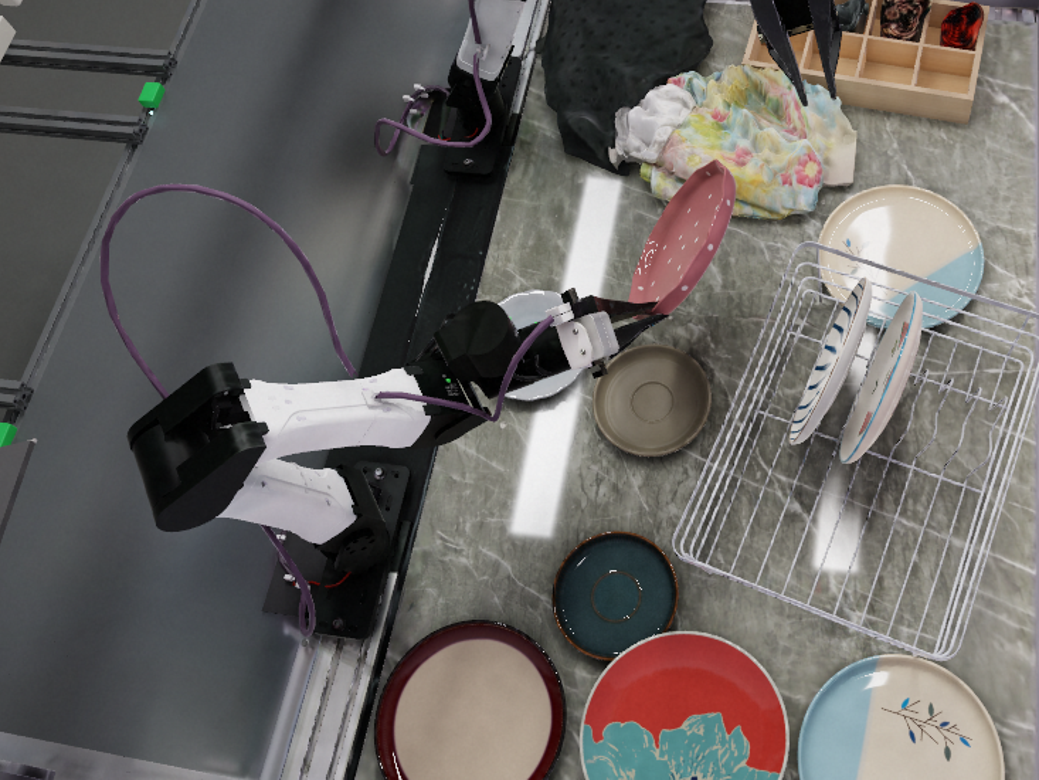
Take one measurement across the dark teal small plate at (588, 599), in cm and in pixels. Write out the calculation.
Actual span ≈ 14.1 cm
Opposite edges: (556, 622), (670, 562)
Apparent span = √((670 - 556)² + (622 - 562)²) = 129 px
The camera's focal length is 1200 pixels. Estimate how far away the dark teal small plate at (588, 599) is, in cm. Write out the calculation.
Distance = focal length · actual span / apparent span = 1200 · 14.1 / 129 = 131.2 cm
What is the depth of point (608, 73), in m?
1.65
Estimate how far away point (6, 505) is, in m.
1.09
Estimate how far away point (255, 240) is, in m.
1.62
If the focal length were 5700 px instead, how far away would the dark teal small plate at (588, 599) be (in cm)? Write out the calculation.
Distance = focal length · actual span / apparent span = 5700 · 14.1 / 129 = 623.0 cm
